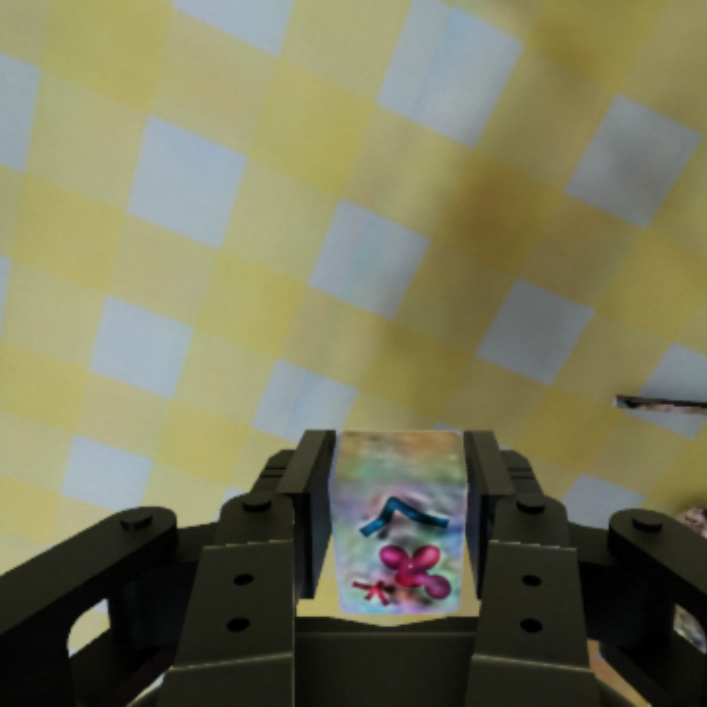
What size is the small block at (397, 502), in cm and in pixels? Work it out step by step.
Physical size ≈ 4.6 cm
Endpoints: (397, 430), (397, 614)
Size in pixels = 614 - 430 = 184 px
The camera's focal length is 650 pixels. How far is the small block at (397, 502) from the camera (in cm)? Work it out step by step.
Depth = focal length * physical size / size in pixels = 650 * 4.6 / 184 = 16.2 cm
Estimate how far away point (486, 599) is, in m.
0.078
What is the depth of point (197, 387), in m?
0.206
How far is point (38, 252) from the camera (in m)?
0.185
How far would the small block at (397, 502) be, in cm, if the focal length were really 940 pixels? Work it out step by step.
Depth = focal length * physical size / size in pixels = 940 * 4.6 / 184 = 23.5 cm
